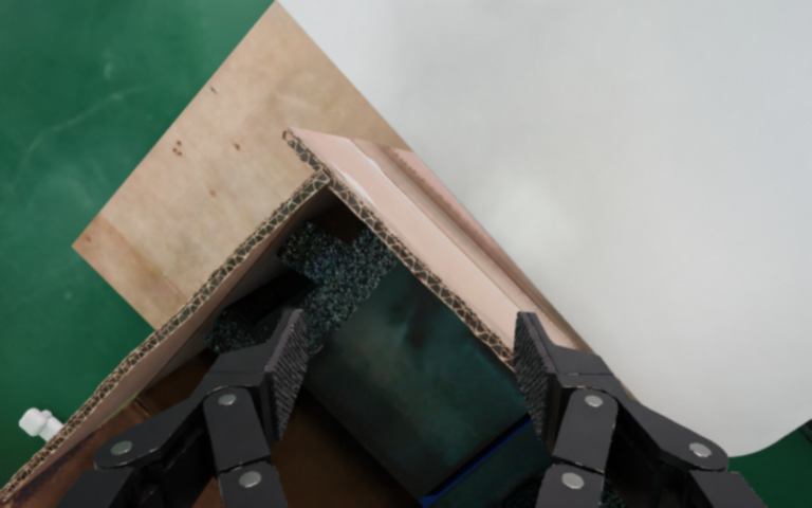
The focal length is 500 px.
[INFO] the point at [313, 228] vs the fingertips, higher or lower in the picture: higher
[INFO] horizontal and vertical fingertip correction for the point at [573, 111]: 124 millimeters right and 54 millimeters up
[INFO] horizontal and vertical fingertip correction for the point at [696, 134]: 211 millimeters right and 39 millimeters up
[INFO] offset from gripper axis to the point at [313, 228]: 69 millimeters left and 26 millimeters down
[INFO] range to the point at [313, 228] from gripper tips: 216 millimeters
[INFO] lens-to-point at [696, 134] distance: 368 millimeters
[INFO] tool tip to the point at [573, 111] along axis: 238 millimeters
